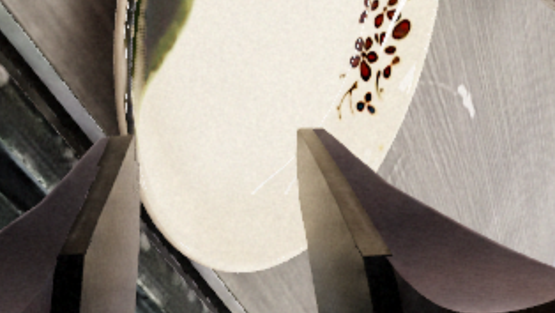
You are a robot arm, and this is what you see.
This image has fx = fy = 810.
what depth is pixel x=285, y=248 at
Depth: 9.5 inches.
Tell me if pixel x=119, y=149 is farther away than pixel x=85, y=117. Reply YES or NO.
NO.
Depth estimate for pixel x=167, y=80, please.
It's 7.7 inches away.
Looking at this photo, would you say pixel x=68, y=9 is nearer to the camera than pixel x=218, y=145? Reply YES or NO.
YES.
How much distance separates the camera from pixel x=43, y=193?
Close to 7.5 inches.
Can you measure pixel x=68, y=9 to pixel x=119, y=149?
They're about 2.1 inches apart.
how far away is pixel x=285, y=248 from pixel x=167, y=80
Approximately 2.8 inches.
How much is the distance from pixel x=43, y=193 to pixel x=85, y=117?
Straight line: 0.8 inches.
